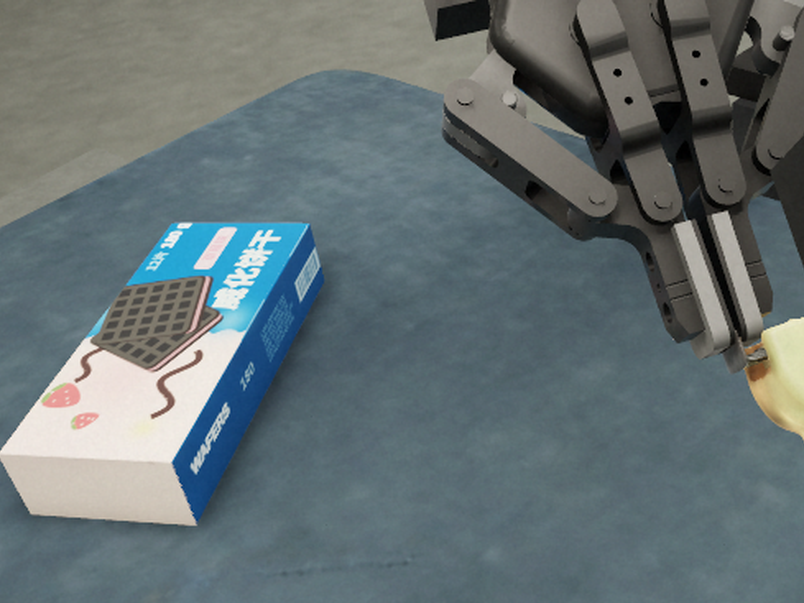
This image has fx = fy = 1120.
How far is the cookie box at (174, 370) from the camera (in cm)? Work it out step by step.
Physical size ≈ 10.6 cm
Edge pixels: (93, 328), (254, 413)
Size in the image = √((254 - 93)² + (413 - 328)²) = 182 px
Distance from the camera = focal length × physical size / size in the image = 1120 × 10.6 / 182 = 65.2 cm
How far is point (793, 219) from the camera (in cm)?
18.8
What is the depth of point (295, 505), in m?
0.569
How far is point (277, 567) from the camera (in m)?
0.537
